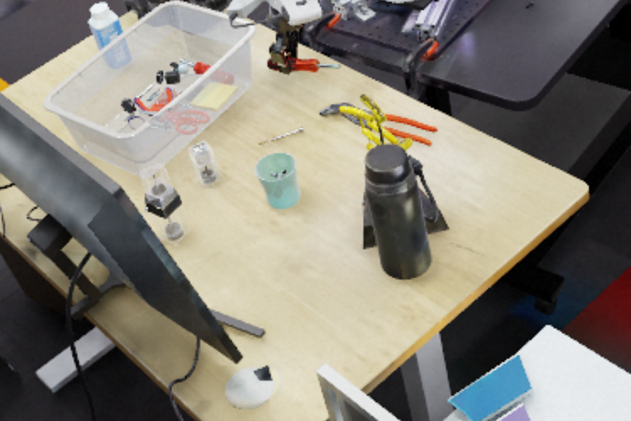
Measured from the camera, the farther of the clear plastic bin at x=118, y=140 and the dark grey water bottle at x=394, y=204 is the clear plastic bin.
The real width of the white oval disc at x=246, y=381 is roughly eight centimetres.
The distance between the lens and the black monitor at x=125, y=250 is one hundred fifty-eight centimetres.
As the crow flies, the black monitor at x=125, y=250 to the dark grey water bottle at x=394, y=204 is forty-four centimetres.
